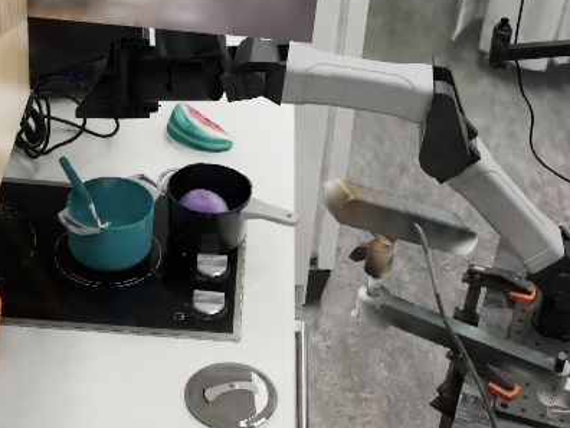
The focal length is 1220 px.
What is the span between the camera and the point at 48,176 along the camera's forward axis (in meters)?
1.783

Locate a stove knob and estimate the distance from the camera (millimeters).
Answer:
(219,262), 1637 millimeters

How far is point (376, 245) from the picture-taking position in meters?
1.133

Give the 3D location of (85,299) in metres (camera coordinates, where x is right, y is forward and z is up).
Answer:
(-0.255, 1.575, -0.109)

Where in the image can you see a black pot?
(192, 234)

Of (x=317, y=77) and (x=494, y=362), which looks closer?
(x=494, y=362)

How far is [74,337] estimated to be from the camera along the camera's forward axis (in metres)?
1.523

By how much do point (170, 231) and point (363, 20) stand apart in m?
0.944

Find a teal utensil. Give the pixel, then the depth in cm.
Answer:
(69, 172), 161.1 cm

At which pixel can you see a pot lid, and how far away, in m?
[238, 385], 1.457 m

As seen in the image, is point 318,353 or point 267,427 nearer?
point 267,427

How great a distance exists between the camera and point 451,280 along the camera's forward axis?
3.076 metres

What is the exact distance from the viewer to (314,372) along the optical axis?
108.94 inches

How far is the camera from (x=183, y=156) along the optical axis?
1.857 m

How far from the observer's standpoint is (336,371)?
277.8 cm

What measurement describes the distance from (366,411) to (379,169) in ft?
3.082

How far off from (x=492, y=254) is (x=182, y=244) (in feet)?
5.461

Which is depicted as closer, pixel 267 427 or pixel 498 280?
pixel 267 427

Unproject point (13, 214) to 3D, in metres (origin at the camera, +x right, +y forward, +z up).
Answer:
(-0.374, 1.698, 0.000)

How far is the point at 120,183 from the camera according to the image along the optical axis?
1657 mm

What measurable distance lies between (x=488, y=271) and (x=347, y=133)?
2.971ft
